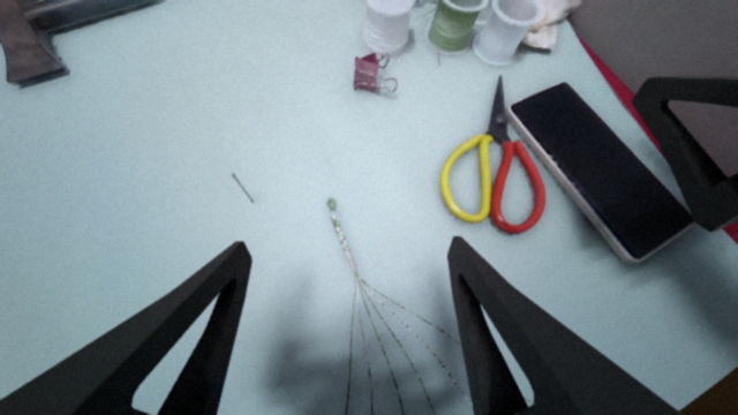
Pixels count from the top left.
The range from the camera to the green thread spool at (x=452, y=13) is 0.247 meters.
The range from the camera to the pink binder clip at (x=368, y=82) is 0.249 meters.
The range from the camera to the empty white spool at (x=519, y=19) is 0.268 meters.
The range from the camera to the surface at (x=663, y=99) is 0.138 meters.
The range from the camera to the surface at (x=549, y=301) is 0.203 meters.
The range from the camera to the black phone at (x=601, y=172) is 0.230 meters.
